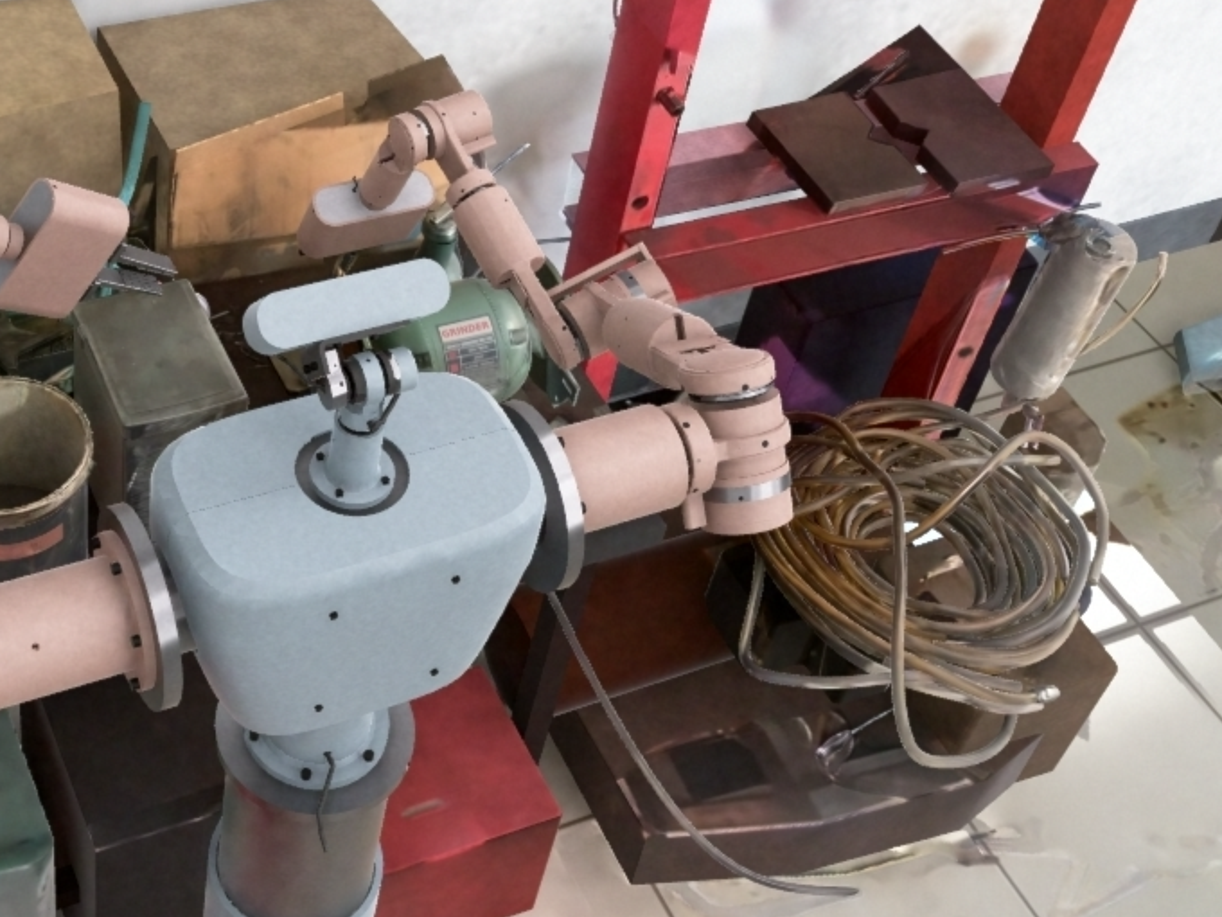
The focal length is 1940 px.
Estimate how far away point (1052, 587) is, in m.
2.669
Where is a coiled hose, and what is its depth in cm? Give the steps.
Position in the image: (1012, 612)
Edges: (753, 547), (1071, 631)
Size in the image = sqrt((1071 - 753)^2 + (631 - 547)^2) = 329 px
True size ≈ 43.6 cm
Distance from the camera = focal length * true size / size in the image = 1940 * 43.6 / 329 = 257.1 cm
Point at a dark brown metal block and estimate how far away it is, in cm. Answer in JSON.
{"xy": [969, 119], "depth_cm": 270.3}
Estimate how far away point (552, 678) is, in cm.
267.5
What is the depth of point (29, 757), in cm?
271.9
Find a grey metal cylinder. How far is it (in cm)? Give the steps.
Position in the image: (1036, 355)
Edges: (1009, 393), (1114, 224)
Size in the image = sqrt((1114 - 1009)^2 + (393 - 224)^2) = 199 px
True size ≈ 29.4 cm
Distance from the camera = focal length * true size / size in the image = 1940 * 29.4 / 199 = 286.6 cm
